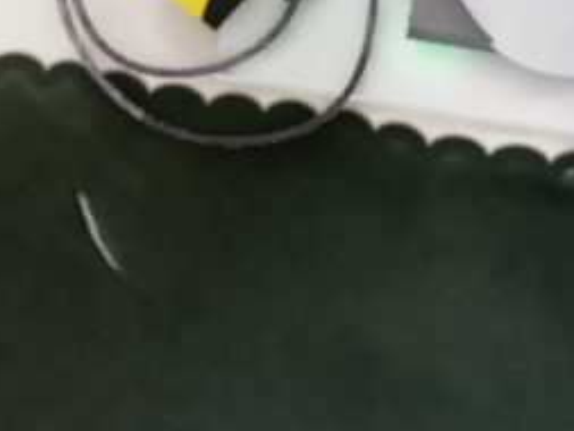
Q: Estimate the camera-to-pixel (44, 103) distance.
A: About 45.3 centimeters.
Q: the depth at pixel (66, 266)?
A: About 44.3 centimeters.
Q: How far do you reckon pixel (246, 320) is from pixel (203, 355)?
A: About 3.2 centimeters.
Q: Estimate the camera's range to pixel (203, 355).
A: About 43.1 centimeters.
